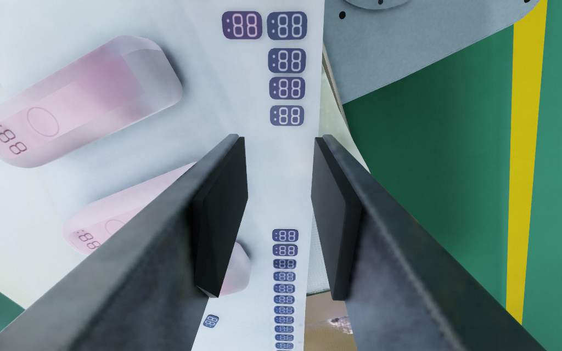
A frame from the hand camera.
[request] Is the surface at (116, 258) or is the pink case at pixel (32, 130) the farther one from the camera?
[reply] The pink case at pixel (32, 130).
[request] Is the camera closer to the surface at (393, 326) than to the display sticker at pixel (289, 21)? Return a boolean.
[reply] True
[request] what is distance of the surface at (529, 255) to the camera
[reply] 114.2 cm.
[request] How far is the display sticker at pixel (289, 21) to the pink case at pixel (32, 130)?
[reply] 12.5 cm.
